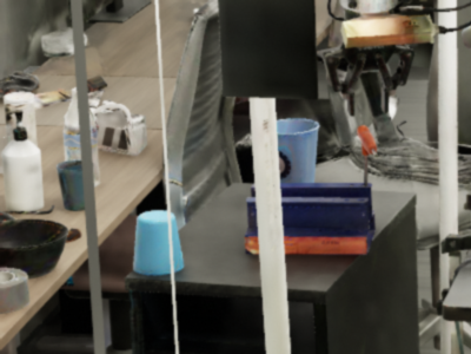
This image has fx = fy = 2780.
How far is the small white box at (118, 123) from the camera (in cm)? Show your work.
Actual size: about 10.5 cm
Edges: (118, 103), (118, 153)
Apparent size = 153 - 103 = 50 px
Depth = focal length * actual size / apparent size = 2780 * 10.5 / 50 = 583.8 cm
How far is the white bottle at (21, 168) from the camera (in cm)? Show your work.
Actual size: about 19.6 cm
Edges: (17, 109), (25, 211)
Apparent size = sqrt((25 - 17)^2 + (211 - 109)^2) = 102 px
Depth = focal length * actual size / apparent size = 2780 * 19.6 / 102 = 534.2 cm
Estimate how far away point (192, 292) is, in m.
4.171
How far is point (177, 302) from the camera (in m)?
4.345
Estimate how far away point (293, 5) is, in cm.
325.4
